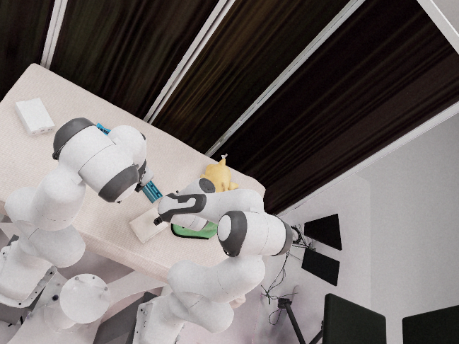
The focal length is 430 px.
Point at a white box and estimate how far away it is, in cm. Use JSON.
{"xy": [39, 119], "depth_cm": 164.8}
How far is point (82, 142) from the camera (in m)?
0.946
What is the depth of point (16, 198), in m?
1.131
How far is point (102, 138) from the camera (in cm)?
97.3
